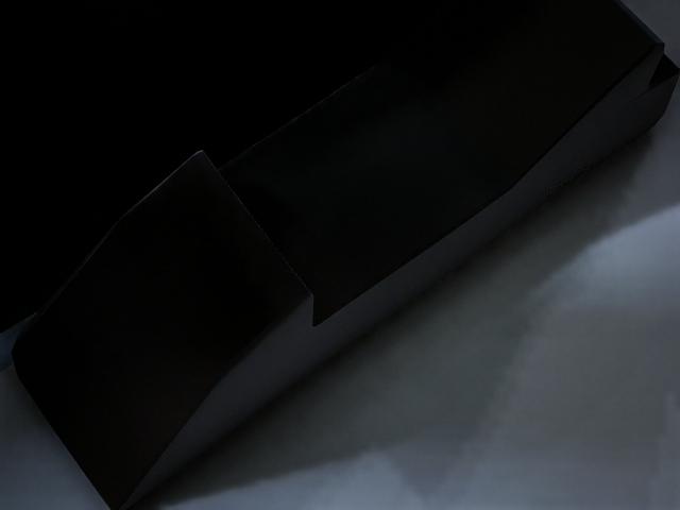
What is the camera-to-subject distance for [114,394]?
1.070 feet

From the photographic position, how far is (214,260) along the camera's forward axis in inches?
12.13

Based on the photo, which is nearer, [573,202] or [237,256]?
[237,256]

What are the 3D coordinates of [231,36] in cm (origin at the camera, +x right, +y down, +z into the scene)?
(-2.6, -5.2, 35.1)

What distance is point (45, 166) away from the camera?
0.341 m

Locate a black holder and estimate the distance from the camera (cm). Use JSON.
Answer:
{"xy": [387, 184], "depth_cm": 34.0}

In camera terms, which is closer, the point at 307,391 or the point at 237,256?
the point at 237,256

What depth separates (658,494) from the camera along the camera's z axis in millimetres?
342

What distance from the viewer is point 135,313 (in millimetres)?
317

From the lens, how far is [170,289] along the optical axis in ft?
1.019

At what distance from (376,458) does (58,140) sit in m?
0.104

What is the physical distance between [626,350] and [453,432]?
4.7 centimetres

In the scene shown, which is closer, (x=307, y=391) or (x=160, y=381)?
(x=160, y=381)

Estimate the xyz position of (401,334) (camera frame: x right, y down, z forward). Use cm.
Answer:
(1.5, 1.9, 35.6)

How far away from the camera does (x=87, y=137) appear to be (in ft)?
1.125

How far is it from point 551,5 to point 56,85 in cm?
11.4

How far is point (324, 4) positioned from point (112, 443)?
0.391 ft

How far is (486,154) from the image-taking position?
345 mm
